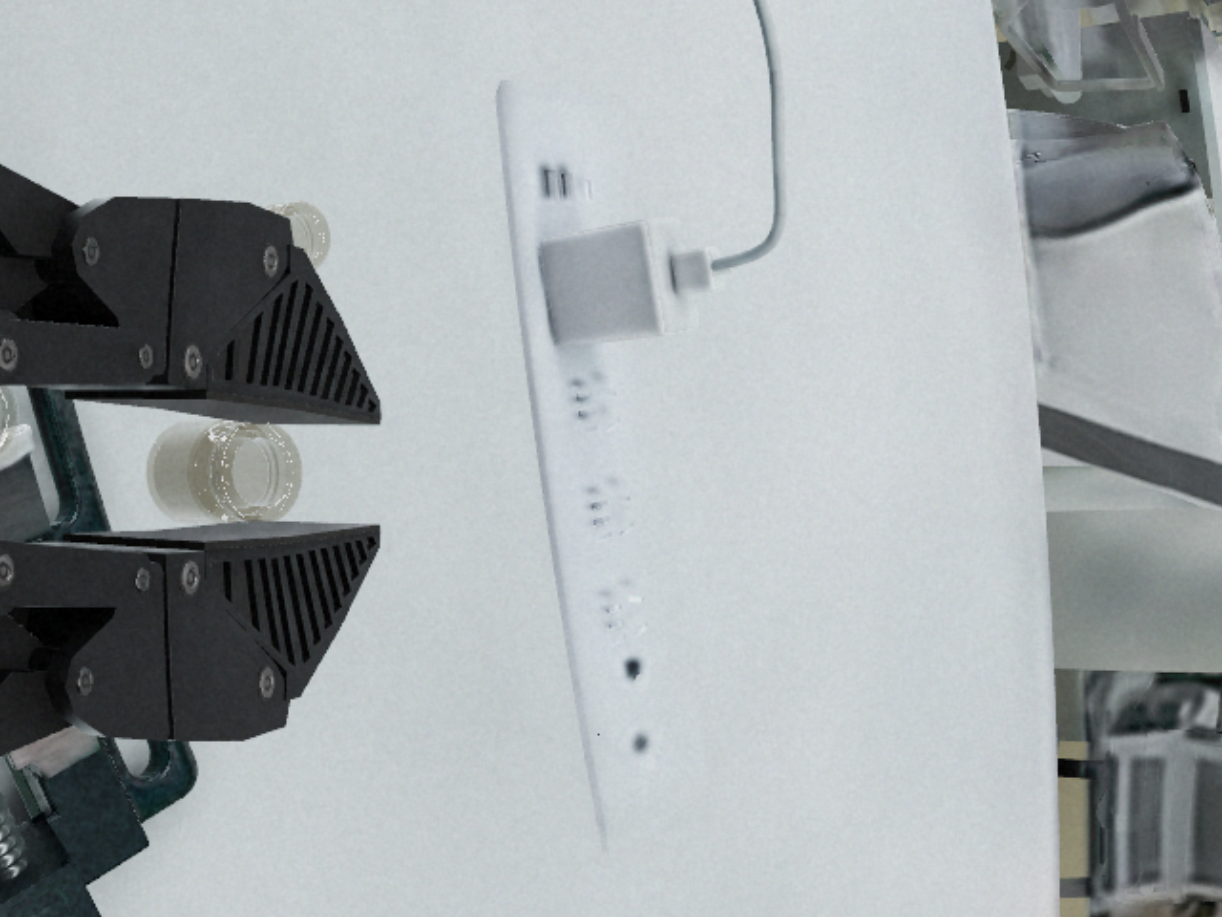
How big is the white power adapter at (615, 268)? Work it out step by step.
True size ≈ 4.1 cm
Endpoints: (608, 225), (629, 339)
Apparent size = √((629 − 608)² + (339 − 225)²) = 116 px
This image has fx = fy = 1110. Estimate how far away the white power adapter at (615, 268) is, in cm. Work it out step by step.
Depth = focal length × true size / apparent size = 1110 × 4.1 / 116 = 39.2 cm
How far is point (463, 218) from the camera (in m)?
0.376
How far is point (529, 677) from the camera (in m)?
0.391
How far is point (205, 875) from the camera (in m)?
0.267
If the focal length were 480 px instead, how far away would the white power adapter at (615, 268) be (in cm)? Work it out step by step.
Depth = focal length × true size / apparent size = 480 × 4.1 / 116 = 17.0 cm
